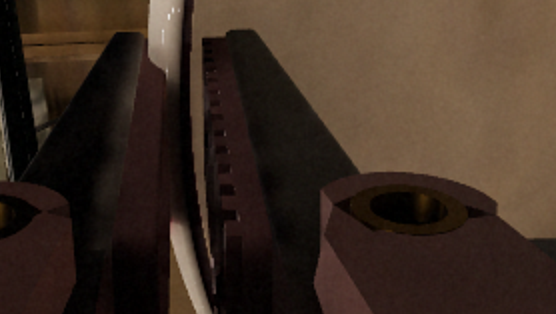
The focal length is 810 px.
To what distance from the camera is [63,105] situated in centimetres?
151.9

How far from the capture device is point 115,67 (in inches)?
3.43

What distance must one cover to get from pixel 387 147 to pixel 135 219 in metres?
0.102

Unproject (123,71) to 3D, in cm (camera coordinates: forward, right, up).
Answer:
(8.6, -1.7, 0.9)

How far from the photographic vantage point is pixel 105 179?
5.9 centimetres

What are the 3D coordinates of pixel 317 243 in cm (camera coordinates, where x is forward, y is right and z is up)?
(5.1, 0.2, -0.5)

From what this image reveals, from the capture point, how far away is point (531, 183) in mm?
190

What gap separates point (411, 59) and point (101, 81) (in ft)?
0.264

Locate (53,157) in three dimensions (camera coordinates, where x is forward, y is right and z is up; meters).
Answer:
(0.063, -0.018, 0.000)

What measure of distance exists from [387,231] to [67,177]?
0.090ft

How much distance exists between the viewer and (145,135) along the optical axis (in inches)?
2.77

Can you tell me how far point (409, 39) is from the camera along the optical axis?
0.148 metres

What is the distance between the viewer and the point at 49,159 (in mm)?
63

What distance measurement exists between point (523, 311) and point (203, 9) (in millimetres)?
84

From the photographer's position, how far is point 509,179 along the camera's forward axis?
0.600ft

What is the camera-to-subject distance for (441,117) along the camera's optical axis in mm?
161
